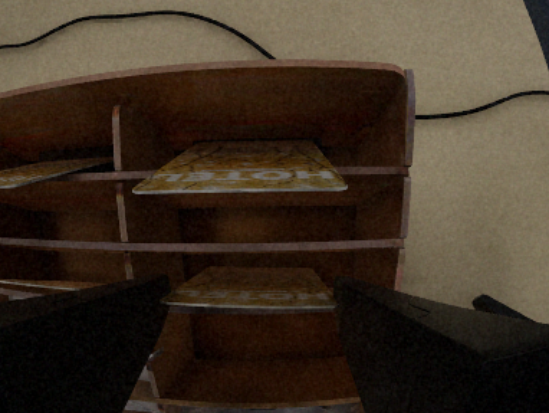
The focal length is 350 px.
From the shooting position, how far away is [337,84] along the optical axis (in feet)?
0.36

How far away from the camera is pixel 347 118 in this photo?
0.14 meters

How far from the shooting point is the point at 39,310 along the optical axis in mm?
53

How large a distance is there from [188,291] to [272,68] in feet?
0.25

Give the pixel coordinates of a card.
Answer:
(216,285)

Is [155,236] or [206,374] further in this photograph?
[206,374]

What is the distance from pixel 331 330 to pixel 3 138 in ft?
0.70

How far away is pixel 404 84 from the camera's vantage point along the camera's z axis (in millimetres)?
108

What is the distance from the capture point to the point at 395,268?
0.12 m

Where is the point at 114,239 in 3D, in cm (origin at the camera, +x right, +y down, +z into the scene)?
(-9.3, 1.9, 18.9)

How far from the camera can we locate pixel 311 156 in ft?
0.40

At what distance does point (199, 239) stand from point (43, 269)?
111 mm

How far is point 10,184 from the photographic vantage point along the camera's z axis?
0.08m

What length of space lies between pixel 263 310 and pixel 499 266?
0.643 feet

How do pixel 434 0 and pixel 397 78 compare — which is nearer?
pixel 397 78

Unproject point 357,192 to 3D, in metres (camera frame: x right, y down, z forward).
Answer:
(0.035, -0.006, 0.146)

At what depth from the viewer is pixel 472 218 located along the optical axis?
227 millimetres
